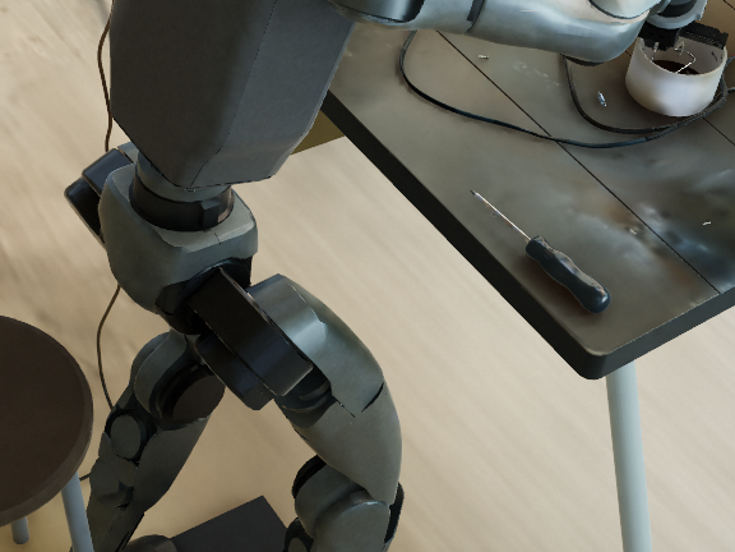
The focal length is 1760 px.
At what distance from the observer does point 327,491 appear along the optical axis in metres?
1.810

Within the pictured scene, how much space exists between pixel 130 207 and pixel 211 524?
75.6cm

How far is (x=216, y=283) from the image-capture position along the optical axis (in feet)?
5.189

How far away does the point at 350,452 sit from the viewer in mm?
1730

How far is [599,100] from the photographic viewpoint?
1680 mm

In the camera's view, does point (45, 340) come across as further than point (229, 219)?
Yes

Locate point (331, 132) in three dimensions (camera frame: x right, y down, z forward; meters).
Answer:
(-0.052, -0.205, 2.508)

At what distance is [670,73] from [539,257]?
0.257 meters

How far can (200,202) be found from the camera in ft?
5.092

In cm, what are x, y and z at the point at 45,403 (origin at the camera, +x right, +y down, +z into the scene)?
(-33.3, 13.1, 182.2)

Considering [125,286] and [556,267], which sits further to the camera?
[125,286]

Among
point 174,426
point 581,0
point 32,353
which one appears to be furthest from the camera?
point 174,426

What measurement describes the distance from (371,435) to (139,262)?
0.998 feet

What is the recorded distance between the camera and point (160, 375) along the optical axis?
75.97 inches

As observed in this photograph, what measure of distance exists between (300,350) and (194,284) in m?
0.113

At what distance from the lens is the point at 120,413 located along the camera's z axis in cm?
200.5

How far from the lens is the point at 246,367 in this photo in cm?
156.8
